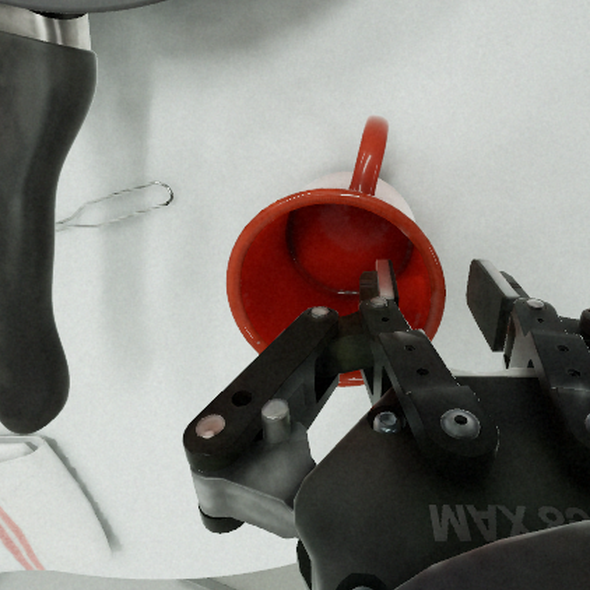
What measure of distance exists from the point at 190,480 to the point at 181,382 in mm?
106

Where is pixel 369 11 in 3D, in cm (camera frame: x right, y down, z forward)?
(3.7, -13.7, 17.9)

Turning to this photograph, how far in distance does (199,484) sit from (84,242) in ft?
0.768

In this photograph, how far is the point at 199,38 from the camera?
0.665 feet

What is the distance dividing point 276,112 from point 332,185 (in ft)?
0.219

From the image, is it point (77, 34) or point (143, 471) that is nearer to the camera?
point (77, 34)

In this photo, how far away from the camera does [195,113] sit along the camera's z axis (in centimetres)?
22.0

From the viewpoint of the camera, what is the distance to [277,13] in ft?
0.619

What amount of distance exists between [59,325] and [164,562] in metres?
0.276

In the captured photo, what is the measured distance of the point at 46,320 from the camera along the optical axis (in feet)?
0.665

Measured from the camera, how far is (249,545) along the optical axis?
1.281ft

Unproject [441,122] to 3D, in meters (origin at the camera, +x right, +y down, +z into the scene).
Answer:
(0.077, -0.091, 0.192)

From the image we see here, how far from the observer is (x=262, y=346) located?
0.592 ft

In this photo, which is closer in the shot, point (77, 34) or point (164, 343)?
point (77, 34)

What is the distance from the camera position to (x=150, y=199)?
250 millimetres

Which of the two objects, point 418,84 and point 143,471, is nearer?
point 418,84

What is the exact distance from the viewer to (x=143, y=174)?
0.243 meters
